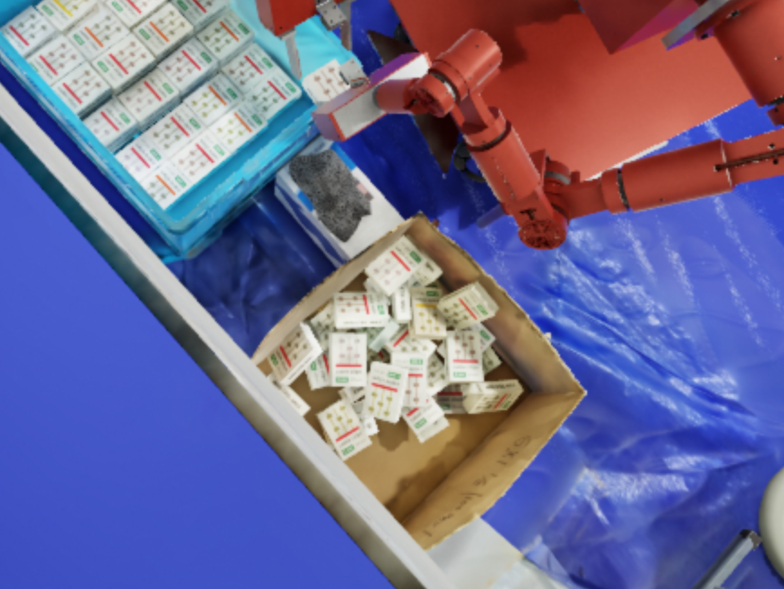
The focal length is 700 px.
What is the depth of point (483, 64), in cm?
79.8
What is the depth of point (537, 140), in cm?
115.3
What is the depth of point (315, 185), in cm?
124.0
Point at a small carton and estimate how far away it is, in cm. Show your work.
Location: (382, 382)
Opposite edges: (379, 419), (390, 365)
Apparent size = √((390 − 379)² + (419 − 365)²) = 55 px
True size ≈ 9.6 cm
Depth = focal length × true size / apparent size = 700 × 9.6 / 55 = 122.2 cm
